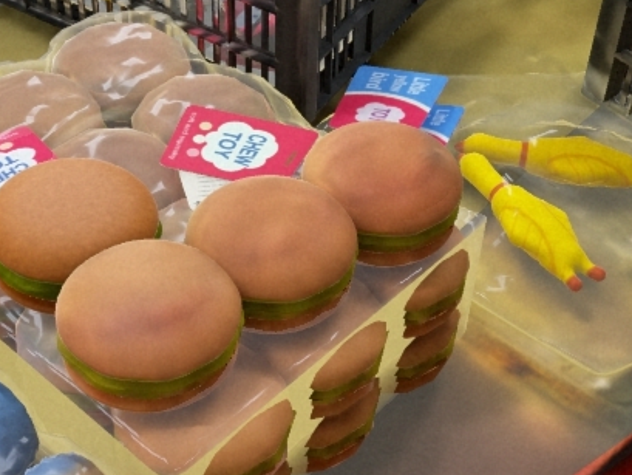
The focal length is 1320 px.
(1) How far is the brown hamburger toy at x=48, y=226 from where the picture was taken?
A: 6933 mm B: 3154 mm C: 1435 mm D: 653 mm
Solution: D
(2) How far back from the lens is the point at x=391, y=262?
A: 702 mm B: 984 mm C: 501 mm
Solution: A
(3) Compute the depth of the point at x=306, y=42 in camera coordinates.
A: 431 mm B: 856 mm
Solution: B
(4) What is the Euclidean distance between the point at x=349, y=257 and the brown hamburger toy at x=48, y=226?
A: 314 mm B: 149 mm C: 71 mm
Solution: B
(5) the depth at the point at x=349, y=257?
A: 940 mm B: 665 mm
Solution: B
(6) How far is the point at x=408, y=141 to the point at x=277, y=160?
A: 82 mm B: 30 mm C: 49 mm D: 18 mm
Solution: A
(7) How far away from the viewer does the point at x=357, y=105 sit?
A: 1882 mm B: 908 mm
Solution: B
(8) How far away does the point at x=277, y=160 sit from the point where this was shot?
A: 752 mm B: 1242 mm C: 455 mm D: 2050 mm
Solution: A
